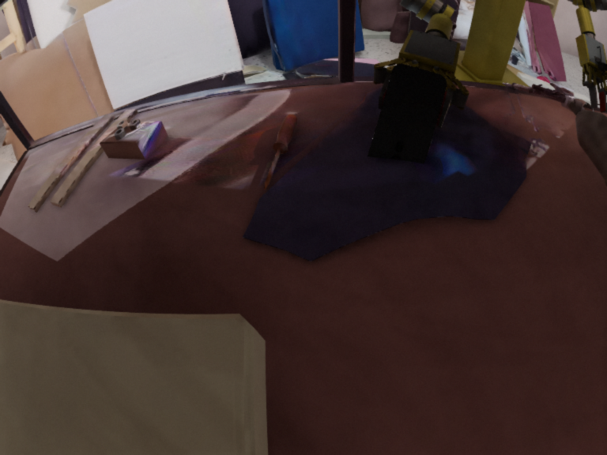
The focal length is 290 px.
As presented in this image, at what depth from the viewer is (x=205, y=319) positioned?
22.0 cm

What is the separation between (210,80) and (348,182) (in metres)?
1.405

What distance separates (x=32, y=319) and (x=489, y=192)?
1.918 feet

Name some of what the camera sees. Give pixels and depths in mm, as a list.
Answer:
- wooden batten [59,169]: 438 mm
- dark narrow post [27,143]: 529 mm
- dark blue cloth [298,212]: 341 mm
- black smartphone [414,100]: 337 mm
- screwdriver [285,133]: 407 mm

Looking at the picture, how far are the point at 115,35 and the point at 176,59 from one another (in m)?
0.409

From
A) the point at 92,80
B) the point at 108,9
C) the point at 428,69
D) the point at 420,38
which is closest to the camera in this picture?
the point at 428,69

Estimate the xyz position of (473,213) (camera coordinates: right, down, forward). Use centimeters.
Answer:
(20.9, -1.7, 32.3)

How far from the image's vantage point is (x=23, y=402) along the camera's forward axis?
16.5 centimetres

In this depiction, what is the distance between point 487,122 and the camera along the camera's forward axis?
43.6cm

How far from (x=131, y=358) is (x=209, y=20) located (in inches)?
63.63

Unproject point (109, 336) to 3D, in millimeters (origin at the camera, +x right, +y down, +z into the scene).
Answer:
(-174, 97, 212)

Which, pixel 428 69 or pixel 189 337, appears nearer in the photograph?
pixel 189 337

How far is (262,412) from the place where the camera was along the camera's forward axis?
0.690ft

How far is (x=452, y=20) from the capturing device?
4.495 ft

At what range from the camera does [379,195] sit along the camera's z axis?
0.335 meters

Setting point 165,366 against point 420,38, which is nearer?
point 165,366

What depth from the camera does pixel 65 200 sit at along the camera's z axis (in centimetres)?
39.9

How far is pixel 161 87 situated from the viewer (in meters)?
1.356
